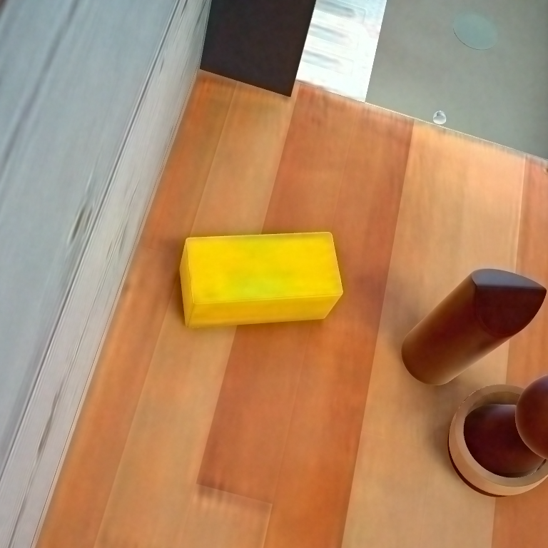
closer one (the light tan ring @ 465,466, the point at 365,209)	light tan ring @ 465,466
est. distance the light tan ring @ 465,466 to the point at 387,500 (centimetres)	3.4
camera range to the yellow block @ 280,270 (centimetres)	30.6
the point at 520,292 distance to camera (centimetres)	27.0
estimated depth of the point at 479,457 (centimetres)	30.3
